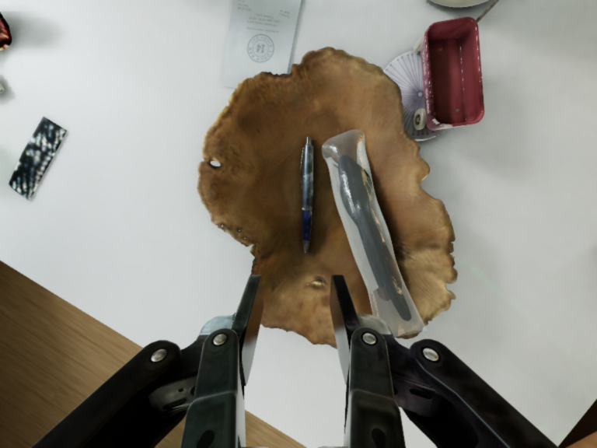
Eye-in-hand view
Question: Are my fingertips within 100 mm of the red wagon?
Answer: No

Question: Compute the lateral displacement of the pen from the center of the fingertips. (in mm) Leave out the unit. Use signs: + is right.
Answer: 11

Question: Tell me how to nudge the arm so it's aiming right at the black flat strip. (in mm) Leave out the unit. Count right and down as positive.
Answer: (-354, -57)

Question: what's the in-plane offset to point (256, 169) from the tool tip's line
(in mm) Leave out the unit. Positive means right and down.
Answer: (-47, -42)

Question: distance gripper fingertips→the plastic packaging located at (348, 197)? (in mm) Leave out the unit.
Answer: 143

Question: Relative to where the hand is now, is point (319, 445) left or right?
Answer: right

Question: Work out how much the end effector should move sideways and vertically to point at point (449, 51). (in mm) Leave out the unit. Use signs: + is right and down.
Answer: (161, -161)

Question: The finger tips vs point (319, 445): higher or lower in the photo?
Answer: Higher

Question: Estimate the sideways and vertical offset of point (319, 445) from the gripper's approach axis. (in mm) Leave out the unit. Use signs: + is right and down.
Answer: (29, 315)

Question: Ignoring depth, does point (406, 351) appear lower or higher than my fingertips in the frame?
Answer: Lower

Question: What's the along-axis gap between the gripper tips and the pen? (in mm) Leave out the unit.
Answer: 154

